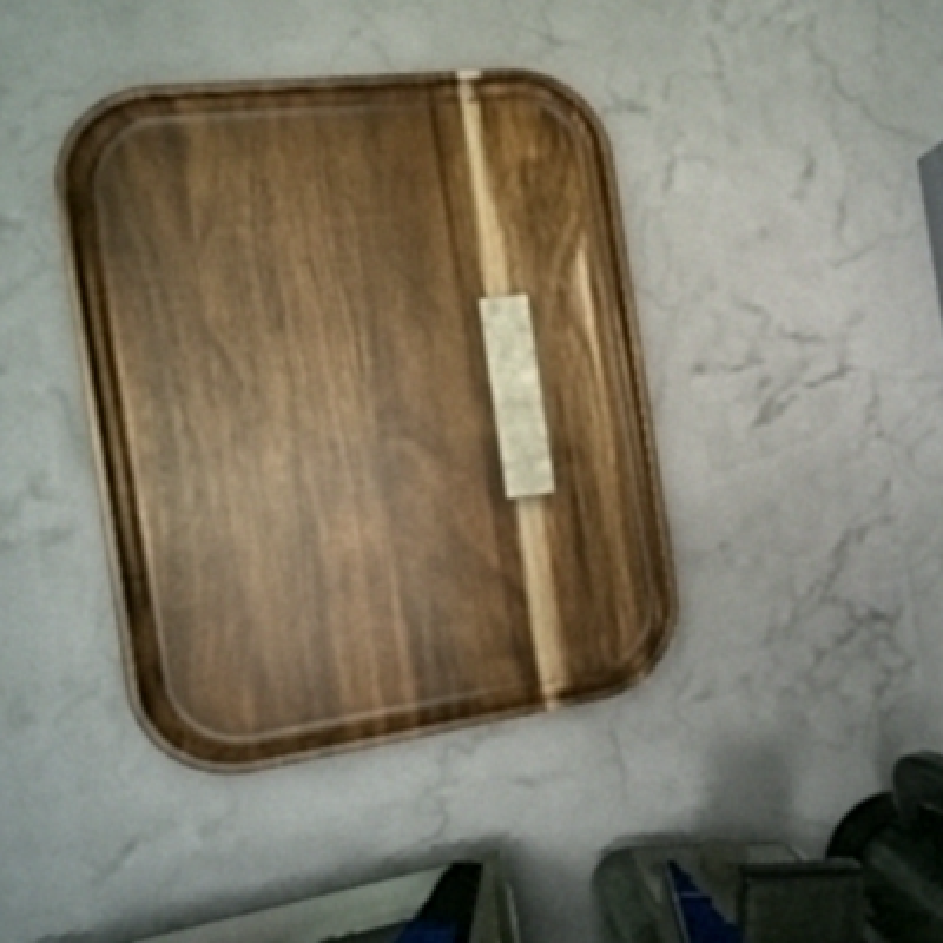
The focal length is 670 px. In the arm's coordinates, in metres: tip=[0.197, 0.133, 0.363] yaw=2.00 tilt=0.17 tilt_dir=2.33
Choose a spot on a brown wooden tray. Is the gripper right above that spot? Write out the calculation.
Brown wooden tray: at (298, 614)
Where the gripper would land: (492, 635)
Offset right in the image ≈ -0.115 m
Offset up in the image ≈ 0.018 m
Image right, in the arm's axes = (cos(yaw), sin(yaw)) = (cos(2.00), sin(2.00)) = (-0.416, 0.909)
Image up, in the arm's axes = (-sin(yaw), cos(yaw)) = (-0.909, -0.416)
Move = offset right * image right + offset up * image up = -0.115 * (-0.416, 0.909) + 0.018 * (-0.909, -0.416) = (0.031, -0.112) m
New position = tip + move = (0.197, 0.133) + (0.031, -0.112) = (0.228, 0.021) m
Distance to move = sqrt(0.031^2 + (-0.112)^2) = 0.116 m
Lined up (within 0.02 m)? 0.116 >= 0.02, so no
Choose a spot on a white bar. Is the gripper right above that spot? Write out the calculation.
White bar: at (512, 404)
Where the gripper would land: (492, 635)
Offset right in the image ≈ 0.012 m
Offset up in the image ≈ 0.143 m
Image right, in the arm's axes = (cos(yaw), sin(yaw)) = (cos(2.00), sin(2.00)) = (-0.416, 0.909)
Image up, in the arm's axes = (-sin(yaw), cos(yaw)) = (-0.909, -0.416)
Move = offset right * image right + offset up * image up = 0.012 * (-0.416, 0.909) + 0.143 * (-0.909, -0.416) = (-0.135, -0.049) m
New position = tip + move = (0.197, 0.133) + (-0.135, -0.049) = (0.062, 0.084) m
Distance to move = sqrt((-0.135)^2 + (-0.049)^2) = 0.144 m
Lined up (within 0.02 m)? 0.144 >= 0.02, so no
